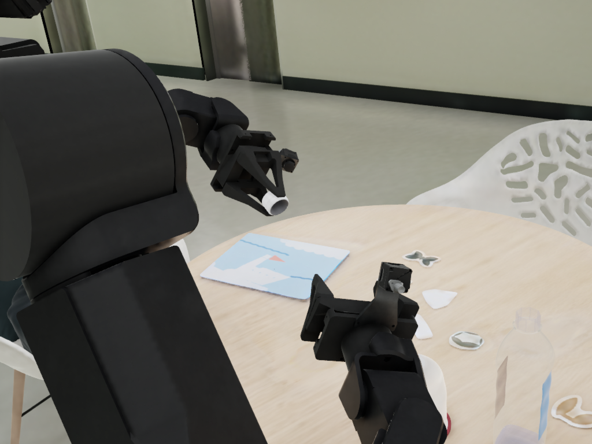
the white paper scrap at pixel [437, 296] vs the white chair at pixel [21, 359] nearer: the white paper scrap
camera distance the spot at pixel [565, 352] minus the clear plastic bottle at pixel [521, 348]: 26 cm
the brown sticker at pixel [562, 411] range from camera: 89 cm
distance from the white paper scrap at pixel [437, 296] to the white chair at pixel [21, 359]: 94 cm
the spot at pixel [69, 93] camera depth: 34 cm
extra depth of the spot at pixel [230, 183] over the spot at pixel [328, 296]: 22 cm
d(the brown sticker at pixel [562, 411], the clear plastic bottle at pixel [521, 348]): 22 cm
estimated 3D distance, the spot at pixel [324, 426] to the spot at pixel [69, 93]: 68 cm
